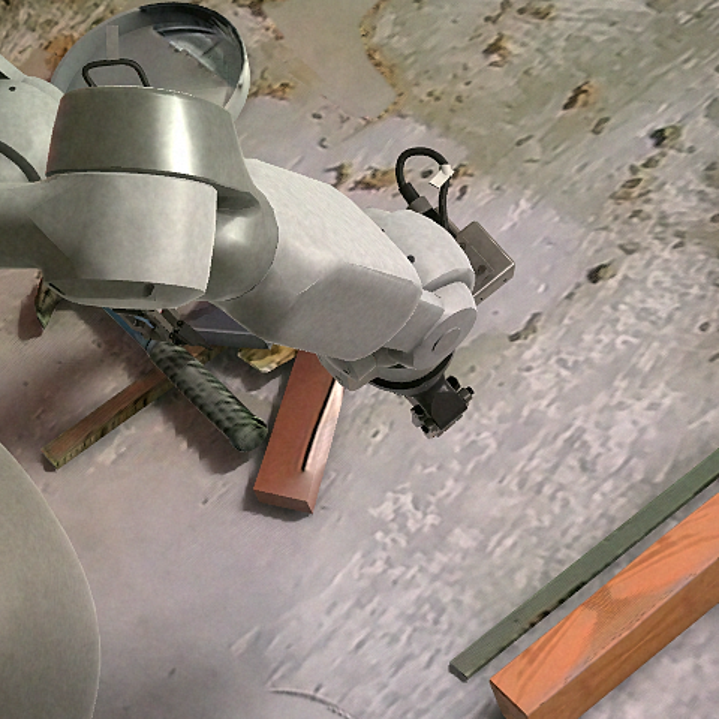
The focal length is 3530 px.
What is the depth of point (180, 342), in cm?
273.3
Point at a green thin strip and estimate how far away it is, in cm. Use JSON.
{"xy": [538, 610], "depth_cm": 255.6}
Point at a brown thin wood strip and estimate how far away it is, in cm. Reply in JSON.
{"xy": [149, 381], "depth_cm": 278.8}
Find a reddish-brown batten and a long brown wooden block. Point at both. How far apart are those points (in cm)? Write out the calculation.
Reddish-brown batten: pixel (288, 478), depth ≈ 267.6 cm
Long brown wooden block: pixel (548, 664), depth ≈ 247.3 cm
Difference across the image ≈ 21.8 cm
Depth difference = 267.6 - 247.3 = 20.3 cm
Straight-line distance = √(difference across the image² + depth difference²) = √(21.8² + 20.3²) = 29.8 cm
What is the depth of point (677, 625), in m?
2.505
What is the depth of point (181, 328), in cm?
272.0
